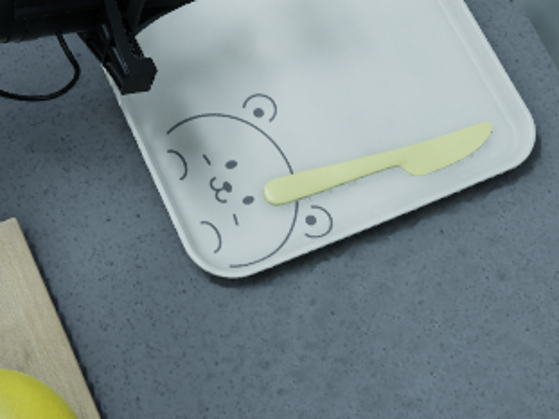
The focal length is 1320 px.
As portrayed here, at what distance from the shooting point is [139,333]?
84.3 centimetres

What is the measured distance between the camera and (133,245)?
2.842 ft

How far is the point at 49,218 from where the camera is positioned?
868 millimetres

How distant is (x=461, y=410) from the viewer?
0.84 meters

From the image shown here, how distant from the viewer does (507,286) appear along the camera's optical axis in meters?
0.88

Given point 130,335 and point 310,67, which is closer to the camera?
point 130,335

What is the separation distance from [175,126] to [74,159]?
72mm

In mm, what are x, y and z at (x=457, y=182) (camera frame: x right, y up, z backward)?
(120, 18, -899)

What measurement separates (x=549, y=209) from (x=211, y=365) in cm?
25.5

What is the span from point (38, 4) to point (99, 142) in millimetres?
150

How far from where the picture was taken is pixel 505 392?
851 millimetres

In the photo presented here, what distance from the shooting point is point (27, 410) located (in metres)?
0.74

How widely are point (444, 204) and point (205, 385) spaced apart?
0.20 meters

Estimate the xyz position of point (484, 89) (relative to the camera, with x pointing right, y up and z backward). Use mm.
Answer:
(144, 85, -935)

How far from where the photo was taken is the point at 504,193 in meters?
0.91

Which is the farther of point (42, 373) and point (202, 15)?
point (202, 15)
